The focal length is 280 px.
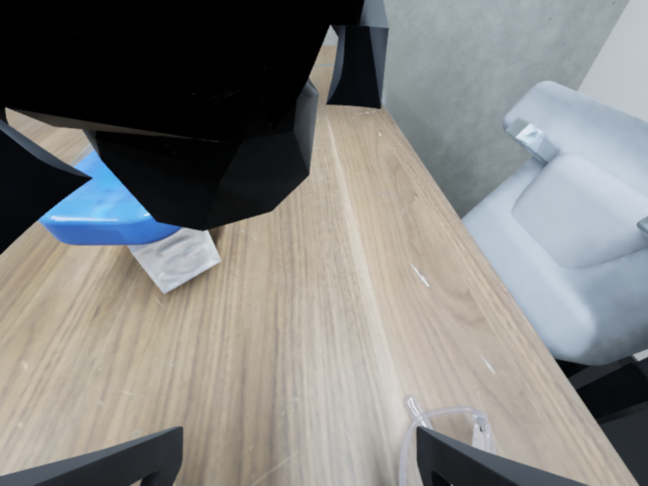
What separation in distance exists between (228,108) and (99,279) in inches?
11.82

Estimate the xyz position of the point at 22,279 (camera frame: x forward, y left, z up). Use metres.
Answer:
(0.246, 0.268, -0.033)

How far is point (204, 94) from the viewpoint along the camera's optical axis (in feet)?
0.050

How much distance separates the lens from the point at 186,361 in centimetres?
19.2

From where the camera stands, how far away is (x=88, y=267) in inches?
9.99

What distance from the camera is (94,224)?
0.153m

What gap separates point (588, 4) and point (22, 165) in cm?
138.4

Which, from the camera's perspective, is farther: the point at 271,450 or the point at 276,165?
the point at 271,450

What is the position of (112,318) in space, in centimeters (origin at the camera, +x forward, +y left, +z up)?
(21.7, 16.5, -5.9)

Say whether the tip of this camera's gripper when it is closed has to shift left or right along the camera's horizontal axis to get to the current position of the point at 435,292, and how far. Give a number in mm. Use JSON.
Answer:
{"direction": "right", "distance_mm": 101}

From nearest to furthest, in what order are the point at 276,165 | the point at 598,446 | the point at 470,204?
the point at 276,165, the point at 598,446, the point at 470,204

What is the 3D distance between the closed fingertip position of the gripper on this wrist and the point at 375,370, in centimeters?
9.1

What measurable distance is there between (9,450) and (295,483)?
167 mm

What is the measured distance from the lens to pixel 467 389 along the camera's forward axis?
0.176 metres

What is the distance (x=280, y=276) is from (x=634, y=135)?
20.38 inches

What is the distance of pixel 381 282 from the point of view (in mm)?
235

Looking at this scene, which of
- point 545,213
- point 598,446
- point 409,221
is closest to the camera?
point 598,446

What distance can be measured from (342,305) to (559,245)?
40.9cm

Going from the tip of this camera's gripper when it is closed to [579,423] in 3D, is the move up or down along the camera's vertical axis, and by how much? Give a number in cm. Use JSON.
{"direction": "down", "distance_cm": 2.9}

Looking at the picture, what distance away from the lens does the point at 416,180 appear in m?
0.339

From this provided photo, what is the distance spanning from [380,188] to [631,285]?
1.142 ft

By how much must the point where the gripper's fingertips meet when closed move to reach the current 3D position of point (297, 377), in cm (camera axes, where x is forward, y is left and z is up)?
(7.8, 0.8, -1.2)

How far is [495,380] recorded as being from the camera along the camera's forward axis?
0.587ft

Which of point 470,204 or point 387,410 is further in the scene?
point 470,204

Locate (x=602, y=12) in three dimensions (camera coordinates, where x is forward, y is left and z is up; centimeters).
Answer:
(86.8, -87.4, 72.3)

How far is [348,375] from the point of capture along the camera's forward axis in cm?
18.3

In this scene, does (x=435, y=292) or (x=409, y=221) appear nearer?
(x=435, y=292)
